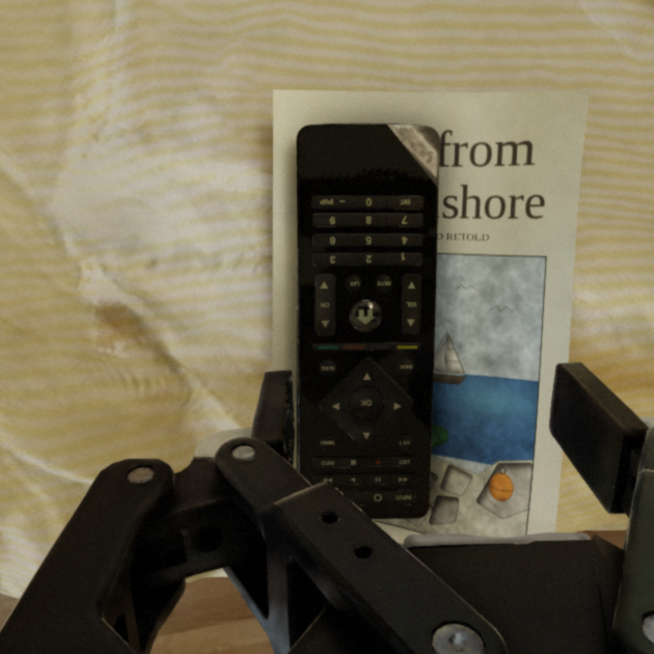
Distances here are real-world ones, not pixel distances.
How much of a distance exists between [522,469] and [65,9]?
303mm

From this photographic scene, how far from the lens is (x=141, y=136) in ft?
0.920

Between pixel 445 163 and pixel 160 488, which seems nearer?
pixel 160 488

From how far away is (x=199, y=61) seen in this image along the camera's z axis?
290 millimetres

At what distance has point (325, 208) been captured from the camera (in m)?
0.225

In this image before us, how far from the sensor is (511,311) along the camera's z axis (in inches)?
9.33

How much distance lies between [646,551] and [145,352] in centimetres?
25.6

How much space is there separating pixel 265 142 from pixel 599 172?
0.586 feet

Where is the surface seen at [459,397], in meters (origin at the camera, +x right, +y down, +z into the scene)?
(0.055, 0.029, 0.250)

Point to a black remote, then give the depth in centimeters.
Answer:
(355, 273), 23.1 centimeters

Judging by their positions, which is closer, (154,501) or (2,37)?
(154,501)

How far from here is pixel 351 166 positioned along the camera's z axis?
0.223 metres

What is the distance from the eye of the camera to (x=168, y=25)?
29.1cm

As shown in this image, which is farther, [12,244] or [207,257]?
[12,244]

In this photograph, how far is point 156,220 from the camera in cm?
28.7

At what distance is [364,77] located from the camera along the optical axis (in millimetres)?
309

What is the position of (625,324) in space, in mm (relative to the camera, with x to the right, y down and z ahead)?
(139, -1, 275)

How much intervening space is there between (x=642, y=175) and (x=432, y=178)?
164 mm
